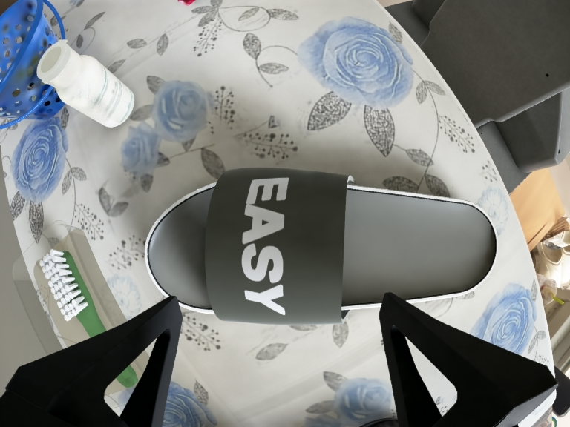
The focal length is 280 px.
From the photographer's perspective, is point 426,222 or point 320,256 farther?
point 426,222

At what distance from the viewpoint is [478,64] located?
27.4 centimetres

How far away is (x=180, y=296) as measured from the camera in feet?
0.61

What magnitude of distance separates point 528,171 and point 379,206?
54.1 cm

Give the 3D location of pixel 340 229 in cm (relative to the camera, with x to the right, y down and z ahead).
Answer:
(2.6, 0.8, 12.9)

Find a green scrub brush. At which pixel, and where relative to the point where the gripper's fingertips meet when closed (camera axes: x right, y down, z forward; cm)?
[59,268], offset (-20.3, 1.0, 7.7)

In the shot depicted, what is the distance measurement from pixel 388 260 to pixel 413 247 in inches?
0.88

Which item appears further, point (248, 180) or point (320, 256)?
point (248, 180)

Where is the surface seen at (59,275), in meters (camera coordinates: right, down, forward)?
(-0.209, 0.057, 0.192)

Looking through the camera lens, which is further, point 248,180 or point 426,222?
point 426,222

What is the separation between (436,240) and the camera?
19.5 cm

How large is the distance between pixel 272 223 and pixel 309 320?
6.0 centimetres

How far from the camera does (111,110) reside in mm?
194

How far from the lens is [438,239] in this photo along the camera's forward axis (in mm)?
195

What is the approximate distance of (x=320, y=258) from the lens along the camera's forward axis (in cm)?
13.0

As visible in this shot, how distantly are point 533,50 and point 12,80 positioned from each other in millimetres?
517

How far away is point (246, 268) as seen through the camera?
14.3 cm

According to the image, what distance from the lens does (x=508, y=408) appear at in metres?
0.03

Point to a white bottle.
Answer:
[96,99]
